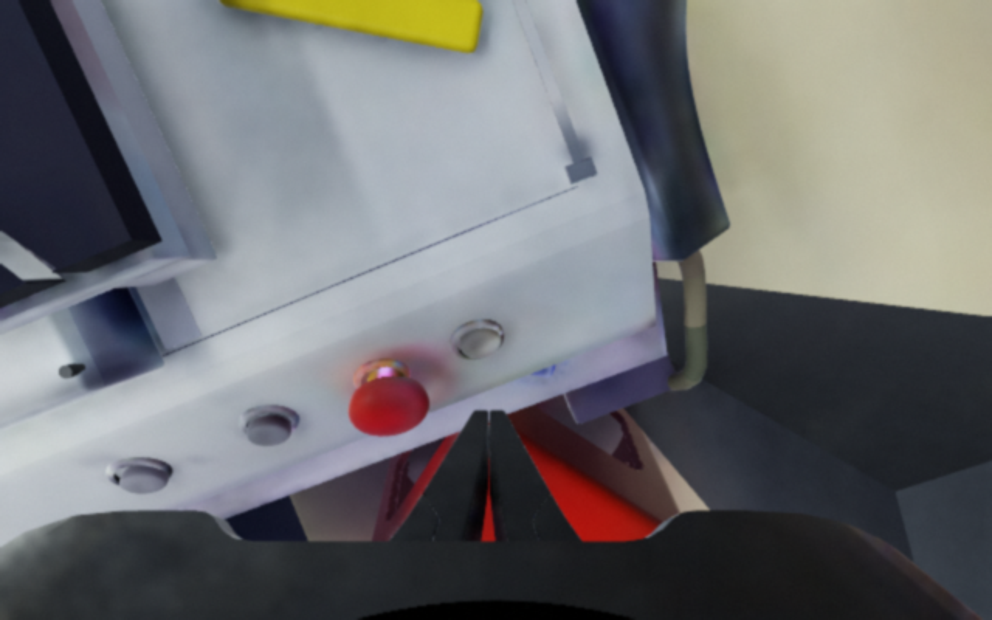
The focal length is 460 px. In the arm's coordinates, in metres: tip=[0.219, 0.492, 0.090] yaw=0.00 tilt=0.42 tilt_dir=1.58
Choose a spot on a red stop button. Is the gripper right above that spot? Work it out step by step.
Red stop button: pixel (368, 406)
Where the gripper would land: (490, 374)
Gap right in the image: about -0.039 m
Gap up in the image: about -0.002 m
Image right, in the arm's axes = (cos(yaw), sin(yaw)) = (cos(0.00), sin(0.00)) = (1.000, 0.000)
Image up, in the arm's axes = (-sin(yaw), cos(yaw)) = (0.000, 1.000)
Move = gap right * image right + gap up * image up = -0.039 * (1.000, 0.000) + (-0.002) * (0.000, 1.000) = (-0.039, -0.002) m
New position = tip + move = (0.219, 0.492) + (-0.039, -0.002) = (0.180, 0.490) m
Distance to move = sqrt((-0.039)^2 + (-0.002)^2) = 0.039 m
Lined up (within 0.02 m)? 0.039 >= 0.02, so no
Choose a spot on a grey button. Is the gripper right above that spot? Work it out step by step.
Grey button: pixel (132, 482)
Where the gripper would land: (490, 374)
Gap right in the image: about -0.131 m
Gap up in the image: about -0.035 m
Image right, in the arm's axes = (cos(yaw), sin(yaw)) = (cos(0.00), sin(0.00)) = (1.000, 0.000)
Image up, in the arm's axes = (-sin(yaw), cos(yaw)) = (0.000, 1.000)
Move = gap right * image right + gap up * image up = -0.131 * (1.000, 0.000) + (-0.035) * (0.000, 1.000) = (-0.131, -0.035) m
New position = tip + move = (0.219, 0.492) + (-0.131, -0.035) = (0.088, 0.457) m
Distance to move = sqrt((-0.131)^2 + (-0.035)^2) = 0.136 m
Lined up (within 0.02 m)? 0.136 >= 0.02, so no
